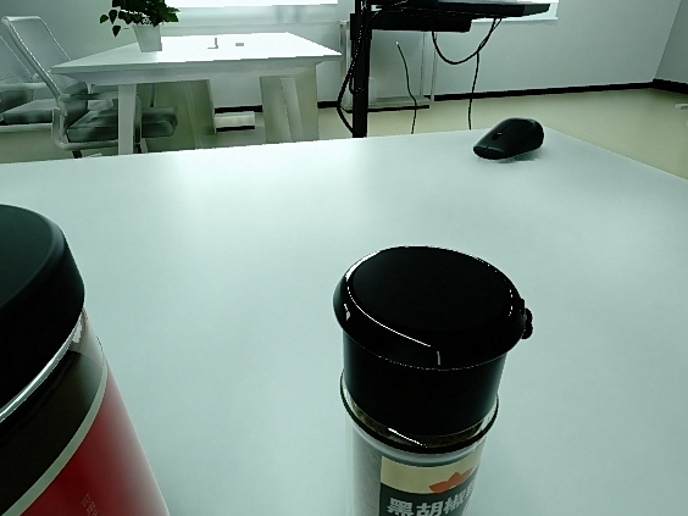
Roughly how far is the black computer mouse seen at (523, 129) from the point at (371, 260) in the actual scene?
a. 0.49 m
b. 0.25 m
a
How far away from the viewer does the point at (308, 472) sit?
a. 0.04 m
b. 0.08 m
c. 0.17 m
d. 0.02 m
c
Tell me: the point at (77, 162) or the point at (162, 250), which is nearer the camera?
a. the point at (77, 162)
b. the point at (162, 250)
b
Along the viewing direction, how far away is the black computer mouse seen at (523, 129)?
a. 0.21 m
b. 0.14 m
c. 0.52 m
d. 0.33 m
c
